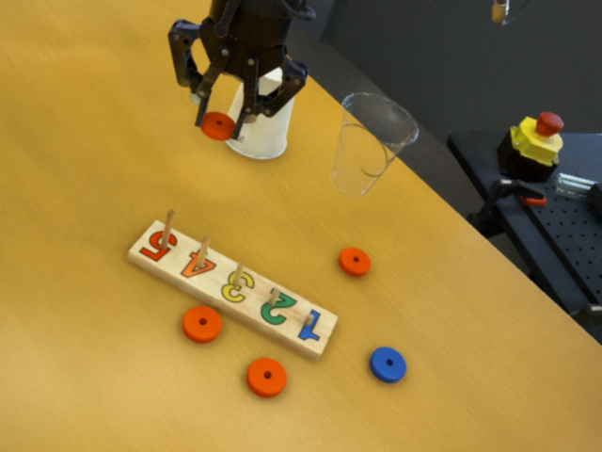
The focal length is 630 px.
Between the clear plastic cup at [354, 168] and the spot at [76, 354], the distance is 0.38 m.
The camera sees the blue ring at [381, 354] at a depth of 0.63 m.
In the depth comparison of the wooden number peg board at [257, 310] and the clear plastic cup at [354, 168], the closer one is the wooden number peg board.
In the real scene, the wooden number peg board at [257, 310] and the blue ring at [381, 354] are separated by 0.13 m, point to point.
